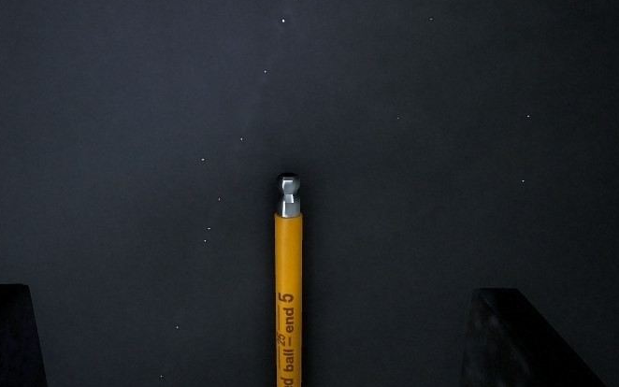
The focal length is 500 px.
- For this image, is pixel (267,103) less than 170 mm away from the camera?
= Yes
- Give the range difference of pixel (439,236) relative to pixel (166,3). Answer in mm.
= 21
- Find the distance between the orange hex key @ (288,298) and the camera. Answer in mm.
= 142
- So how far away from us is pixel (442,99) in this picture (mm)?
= 133
